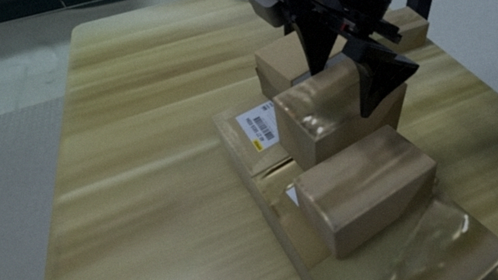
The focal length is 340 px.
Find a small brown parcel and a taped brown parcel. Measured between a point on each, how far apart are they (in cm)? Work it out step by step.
Small brown parcel: at (369, 191), depth ≈ 33.5 cm
Taped brown parcel: at (434, 234), depth ≈ 35.1 cm
Offset in the image plane ≈ 8.6 cm
Depth offset = 35.1 - 33.5 = 1.6 cm
Total distance = √(offset in the image plane² + depth offset²) = √(8.6² + 1.6²) = 8.7 cm
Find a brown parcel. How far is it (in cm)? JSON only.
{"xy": [244, 147], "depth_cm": 46.4}
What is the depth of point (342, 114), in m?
0.373
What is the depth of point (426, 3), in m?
1.017
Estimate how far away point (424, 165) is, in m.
0.351
